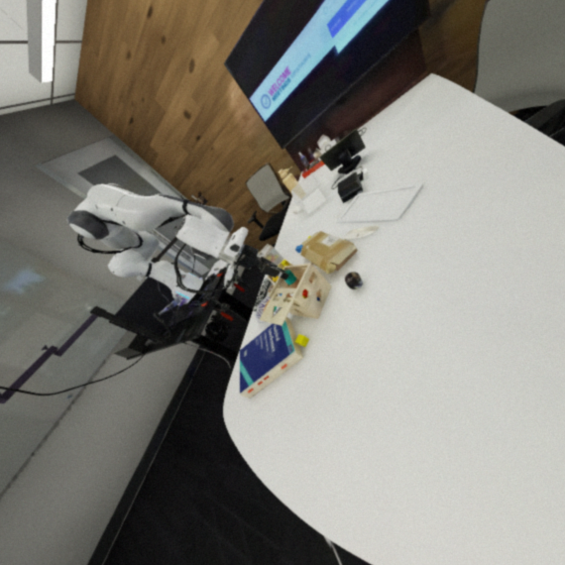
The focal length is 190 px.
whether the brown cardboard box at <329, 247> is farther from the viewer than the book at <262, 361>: Yes.
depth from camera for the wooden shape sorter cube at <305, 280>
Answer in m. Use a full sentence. The wooden shape sorter cube at <305, 280> appears at a camera distance of 0.633 m.
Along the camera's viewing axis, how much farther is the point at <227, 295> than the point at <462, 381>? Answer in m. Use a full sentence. The depth of the point at <227, 295> minus the depth of the point at <462, 381> comes out to 0.876 m.
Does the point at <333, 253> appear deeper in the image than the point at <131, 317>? No.
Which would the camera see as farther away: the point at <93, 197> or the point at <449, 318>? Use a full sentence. Comparing the point at <93, 197> with the point at <449, 318>, the object at greater depth is the point at <93, 197>.
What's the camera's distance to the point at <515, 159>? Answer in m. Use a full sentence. The point at <515, 159> lies at roughly 0.513 m from the camera.
